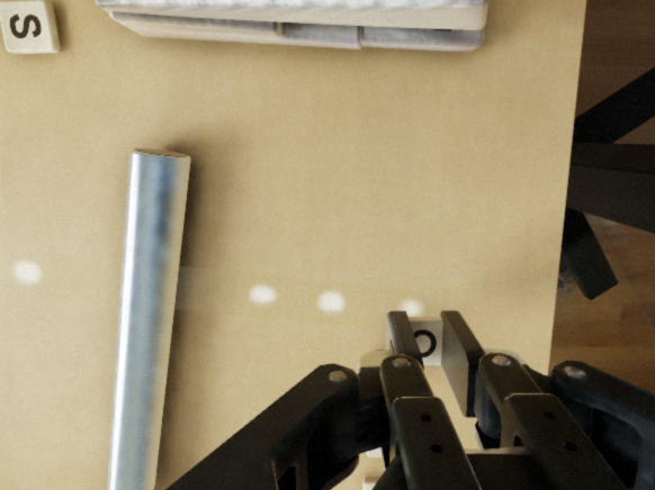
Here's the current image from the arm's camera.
What lateral offset do the fingertips have to make up to be aligned with the spatula at 140,369?
(a) left 0.116 m (b) right 0.116 m
-> (a) left 0.116 m
Along the direction of approach, how far does the spatula at 140,369 lie ahead of the tips?
-> 0.010 m
Say whether I should move up or down, in my camera's view, to point at the spatula at 140,369.
(a) down (b) up
-> (a) down
